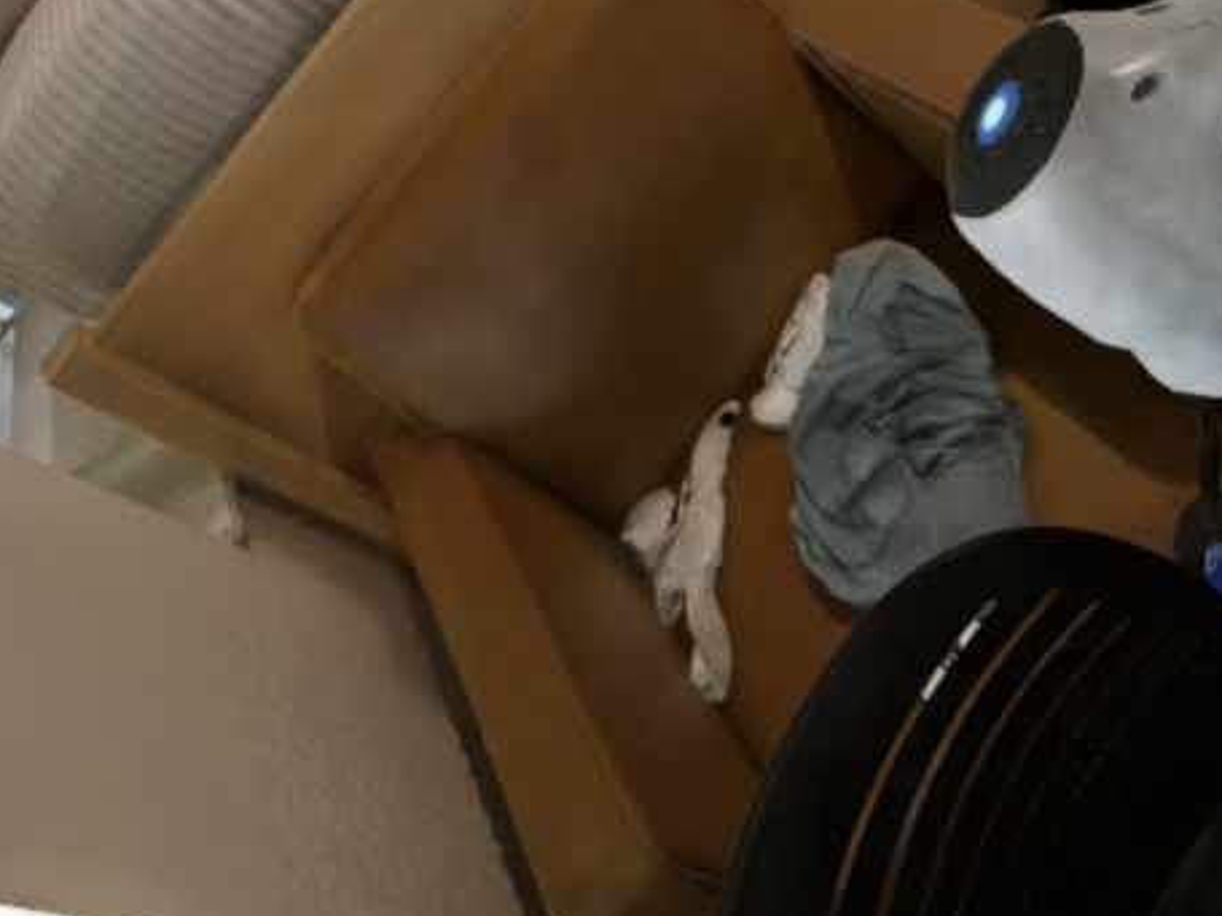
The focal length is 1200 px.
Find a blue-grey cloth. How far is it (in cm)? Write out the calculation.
Position in the image: (901, 487)
Edges: (791, 459), (998, 370)
Size in pixels = sqrt((998 - 791)**2 + (459 - 370)**2) = 225 px
Actual size ~ 21.7 cm
Depth = focal length * actual size / size in pixels = 1200 * 21.7 / 225 = 115.7 cm
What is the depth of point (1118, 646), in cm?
64.4
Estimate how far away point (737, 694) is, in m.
1.19
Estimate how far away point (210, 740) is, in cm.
106.8
